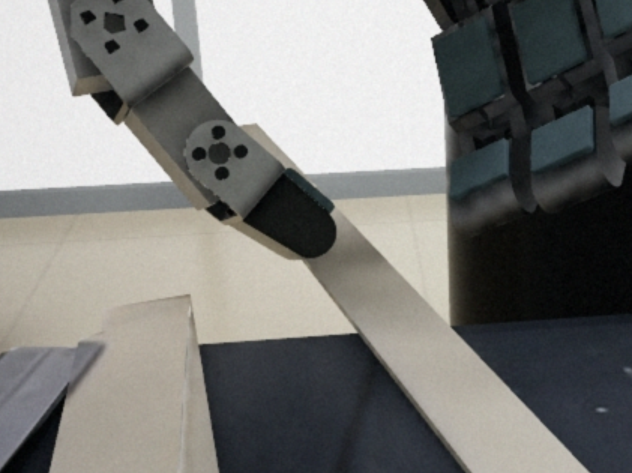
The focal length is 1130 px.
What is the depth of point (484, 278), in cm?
56.2
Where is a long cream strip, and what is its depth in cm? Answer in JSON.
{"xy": [141, 419], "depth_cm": 27.4}
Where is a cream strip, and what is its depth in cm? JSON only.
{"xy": [497, 449], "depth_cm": 26.3}
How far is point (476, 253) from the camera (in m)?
0.562
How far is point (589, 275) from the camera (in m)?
0.533
